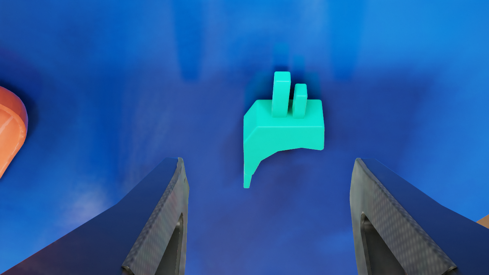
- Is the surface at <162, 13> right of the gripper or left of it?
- Left
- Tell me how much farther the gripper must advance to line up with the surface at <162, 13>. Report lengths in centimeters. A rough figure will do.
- 1 centimeter
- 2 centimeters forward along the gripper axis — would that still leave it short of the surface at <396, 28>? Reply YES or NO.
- NO
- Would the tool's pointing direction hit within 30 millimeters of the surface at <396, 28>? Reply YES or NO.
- NO
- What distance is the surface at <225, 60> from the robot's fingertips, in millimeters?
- 31 millimeters
